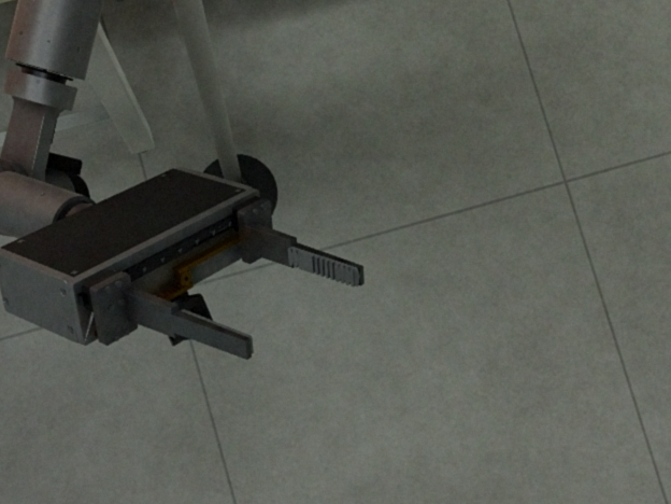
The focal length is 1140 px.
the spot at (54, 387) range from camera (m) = 1.64
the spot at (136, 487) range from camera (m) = 1.62
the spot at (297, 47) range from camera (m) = 1.73
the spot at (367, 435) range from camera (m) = 1.64
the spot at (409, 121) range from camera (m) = 1.72
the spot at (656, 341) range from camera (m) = 1.67
